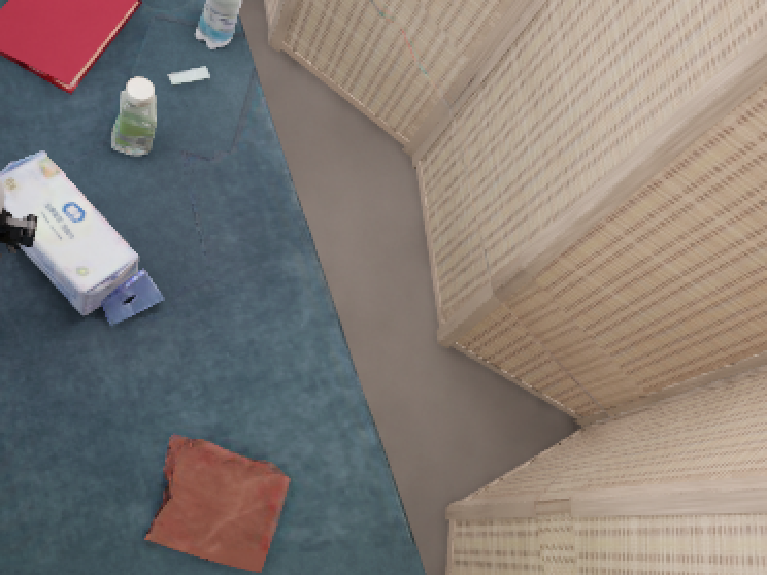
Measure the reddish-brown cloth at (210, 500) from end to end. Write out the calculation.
Actual span ≈ 17.3 cm
Edge pixels: (165, 488), (278, 520)
Span in pixels = √((278 - 165)² + (520 - 488)²) = 117 px
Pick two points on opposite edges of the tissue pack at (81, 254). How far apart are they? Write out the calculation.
Actual span ≈ 27.0 cm
Edge pixels: (5, 169), (135, 314)
Span in pixels = √((135 - 5)² + (314 - 169)²) = 195 px
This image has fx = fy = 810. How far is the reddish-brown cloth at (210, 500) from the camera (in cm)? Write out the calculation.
Distance from the camera = focal length · actual span / span in pixels = 810 · 17.3 / 117 = 119.8 cm
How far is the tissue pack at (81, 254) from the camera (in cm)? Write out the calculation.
Distance from the camera = focal length · actual span / span in pixels = 810 · 27.0 / 195 = 112.2 cm
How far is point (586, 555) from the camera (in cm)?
147.4
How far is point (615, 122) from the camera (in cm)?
142.5
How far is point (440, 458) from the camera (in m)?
2.144
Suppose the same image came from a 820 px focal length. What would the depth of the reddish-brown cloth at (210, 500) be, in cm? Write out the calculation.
Distance from the camera = focal length · actual span / span in pixels = 820 · 17.3 / 117 = 121.2 cm
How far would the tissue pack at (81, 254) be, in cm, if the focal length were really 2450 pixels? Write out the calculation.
Distance from the camera = focal length · actual span / span in pixels = 2450 · 27.0 / 195 = 339.2 cm
